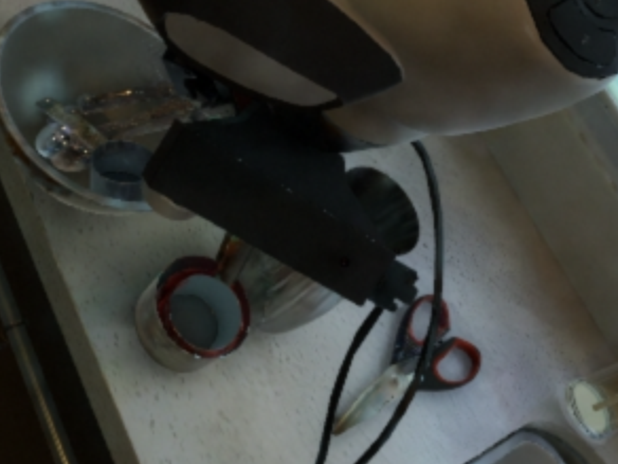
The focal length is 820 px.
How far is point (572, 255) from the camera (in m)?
0.971
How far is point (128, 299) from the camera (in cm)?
65.1
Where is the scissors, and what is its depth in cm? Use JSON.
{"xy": [388, 386], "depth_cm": 73.2}
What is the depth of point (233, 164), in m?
0.397
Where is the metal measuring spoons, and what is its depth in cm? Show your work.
Position in the image: (77, 155)
Edges: (41, 131), (86, 167)
Apparent size = √((86 − 41)² + (167 − 131)²) = 58 px
Actual size ≈ 4.6 cm
Distance from the camera = focal length × actual size / apparent size = 820 × 4.6 / 58 = 65.0 cm
